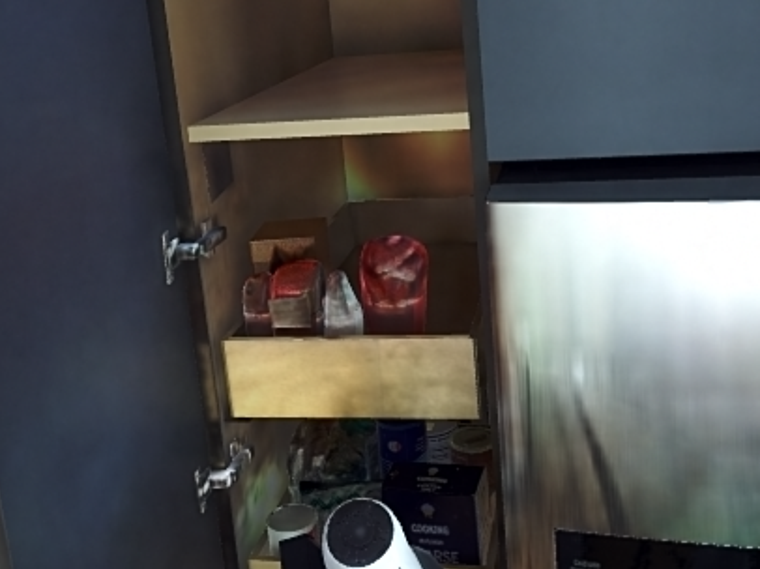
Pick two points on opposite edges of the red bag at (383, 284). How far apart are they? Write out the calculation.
Physical span ≈ 8.5 cm
Endpoints: (361, 284), (426, 284)
Apparent span = 426 - 361 = 65 px
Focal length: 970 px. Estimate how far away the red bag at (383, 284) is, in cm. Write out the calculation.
Distance from the camera = focal length × physical span / apparent span = 970 × 8.5 / 65 = 126.8 cm
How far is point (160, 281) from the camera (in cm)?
112.7
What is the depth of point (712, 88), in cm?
100.3
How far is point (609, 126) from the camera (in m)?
1.033
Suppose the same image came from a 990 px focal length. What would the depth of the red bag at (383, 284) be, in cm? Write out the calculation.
Distance from the camera = focal length × physical span / apparent span = 990 × 8.5 / 65 = 129.5 cm
